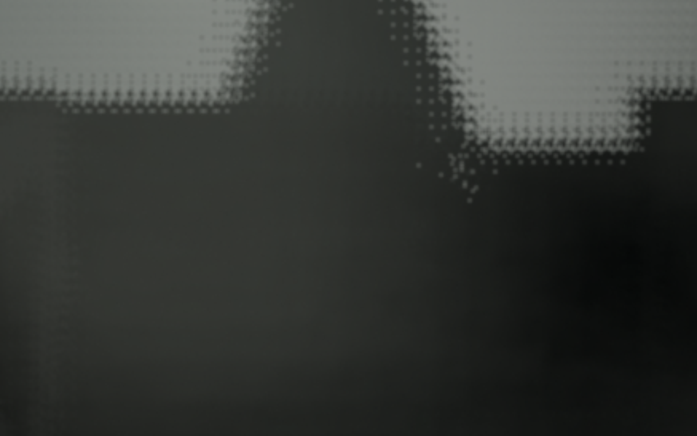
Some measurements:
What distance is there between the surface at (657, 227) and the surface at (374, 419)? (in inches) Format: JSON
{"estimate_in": 1.1}
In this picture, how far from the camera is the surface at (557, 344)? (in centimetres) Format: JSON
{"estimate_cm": 10.2}
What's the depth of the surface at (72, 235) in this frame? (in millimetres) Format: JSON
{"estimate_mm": 99}
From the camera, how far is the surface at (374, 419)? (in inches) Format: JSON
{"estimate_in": 4.0}
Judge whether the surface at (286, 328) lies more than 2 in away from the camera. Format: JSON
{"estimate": true}
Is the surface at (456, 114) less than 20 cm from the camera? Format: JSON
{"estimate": true}
